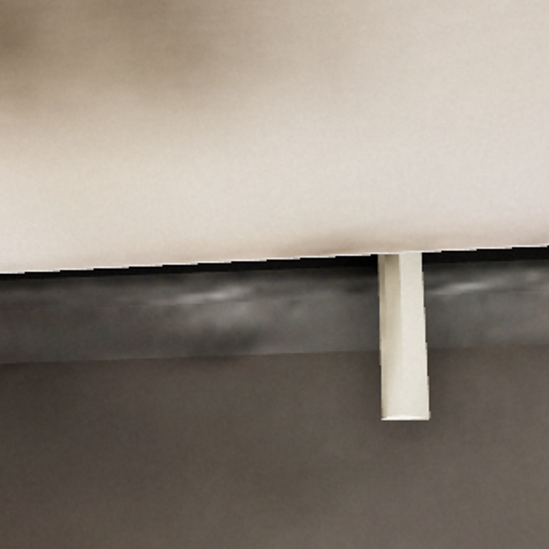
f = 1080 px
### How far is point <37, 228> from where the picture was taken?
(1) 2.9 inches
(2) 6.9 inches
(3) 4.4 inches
(2) 6.9 inches

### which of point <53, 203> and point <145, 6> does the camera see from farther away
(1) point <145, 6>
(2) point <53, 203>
(2) point <53, 203>

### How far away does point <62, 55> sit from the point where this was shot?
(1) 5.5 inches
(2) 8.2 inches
(1) 5.5 inches

